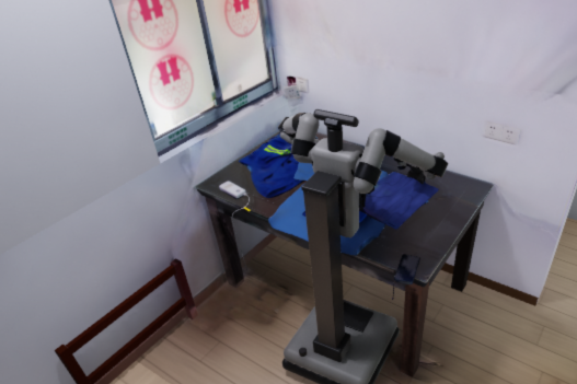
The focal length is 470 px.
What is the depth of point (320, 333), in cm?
232.5
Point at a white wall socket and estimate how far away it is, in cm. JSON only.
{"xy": [505, 136], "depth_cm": 239.1}
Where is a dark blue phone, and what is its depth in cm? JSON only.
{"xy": [402, 275], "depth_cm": 202.6}
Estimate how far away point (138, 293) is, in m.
2.460
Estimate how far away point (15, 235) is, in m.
1.891
